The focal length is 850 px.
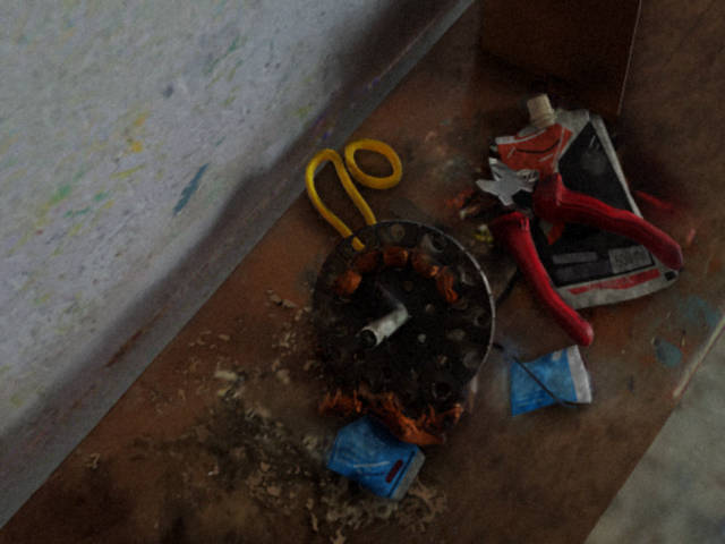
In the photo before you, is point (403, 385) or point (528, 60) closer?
point (403, 385)

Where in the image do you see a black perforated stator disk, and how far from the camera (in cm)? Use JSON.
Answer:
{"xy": [389, 275], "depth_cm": 63.2}

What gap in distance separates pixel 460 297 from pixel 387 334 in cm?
6.2

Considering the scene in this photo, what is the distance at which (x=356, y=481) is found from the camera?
2.056 feet

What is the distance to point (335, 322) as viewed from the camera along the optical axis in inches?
25.74

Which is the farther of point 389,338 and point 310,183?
point 310,183

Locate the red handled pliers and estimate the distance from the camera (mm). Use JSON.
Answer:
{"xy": [562, 198], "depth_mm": 694}

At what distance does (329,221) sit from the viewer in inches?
28.23

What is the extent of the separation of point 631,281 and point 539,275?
7.7 centimetres

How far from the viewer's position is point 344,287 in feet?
2.085

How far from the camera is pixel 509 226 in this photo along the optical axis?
2.263 ft

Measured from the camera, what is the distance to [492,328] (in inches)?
24.06

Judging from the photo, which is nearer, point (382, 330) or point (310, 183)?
point (382, 330)

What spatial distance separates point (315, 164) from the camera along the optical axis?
0.731 metres

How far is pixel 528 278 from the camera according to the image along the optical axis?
678 millimetres

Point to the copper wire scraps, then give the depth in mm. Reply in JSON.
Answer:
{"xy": [338, 398], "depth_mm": 648}

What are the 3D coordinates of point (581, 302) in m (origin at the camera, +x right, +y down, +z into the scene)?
(0.175, 0.024, 0.680)

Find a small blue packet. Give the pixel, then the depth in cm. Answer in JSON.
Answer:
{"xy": [391, 464], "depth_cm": 63.3}

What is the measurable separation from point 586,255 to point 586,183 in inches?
2.68

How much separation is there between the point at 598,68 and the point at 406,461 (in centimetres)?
39.5

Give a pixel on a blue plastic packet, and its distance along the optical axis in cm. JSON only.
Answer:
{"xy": [544, 384], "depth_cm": 65.2}

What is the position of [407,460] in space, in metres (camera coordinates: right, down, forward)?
(0.033, 0.140, 0.633)
